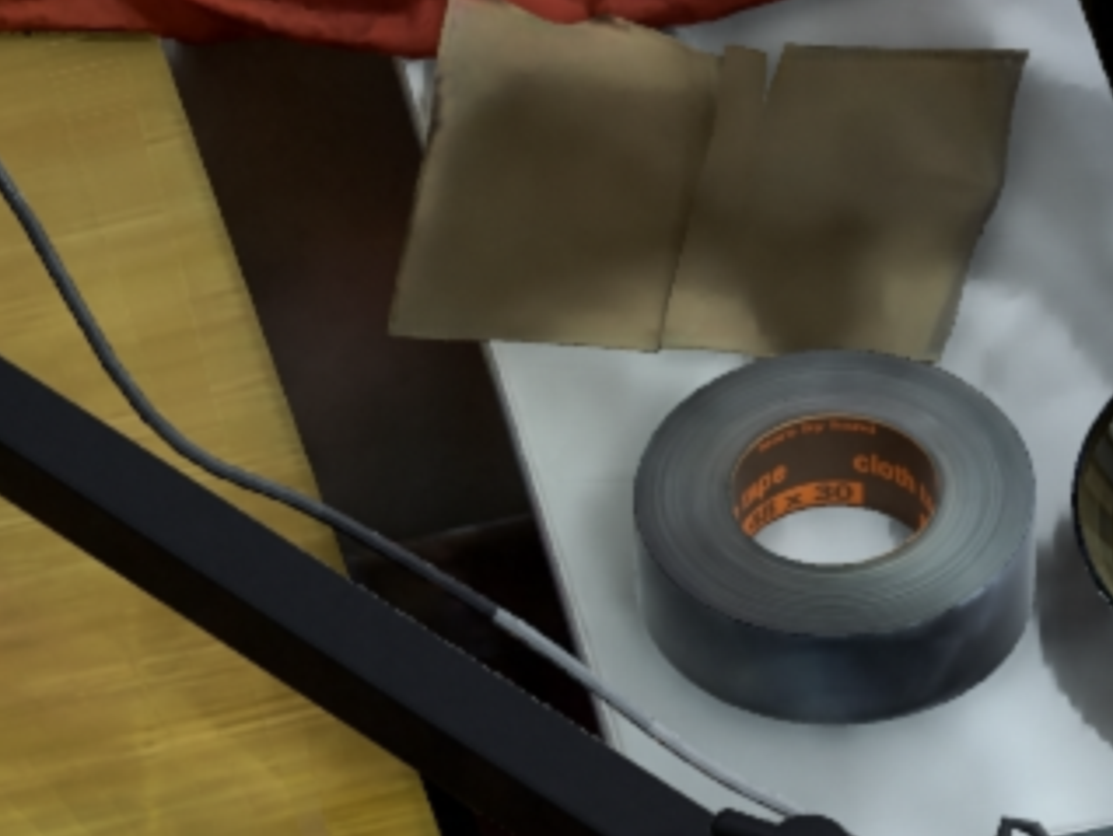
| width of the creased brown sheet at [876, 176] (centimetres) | 22 |
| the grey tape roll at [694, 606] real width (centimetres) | 14 |
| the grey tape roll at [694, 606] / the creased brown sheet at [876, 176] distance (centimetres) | 28 |
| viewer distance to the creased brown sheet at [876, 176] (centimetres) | 233 |
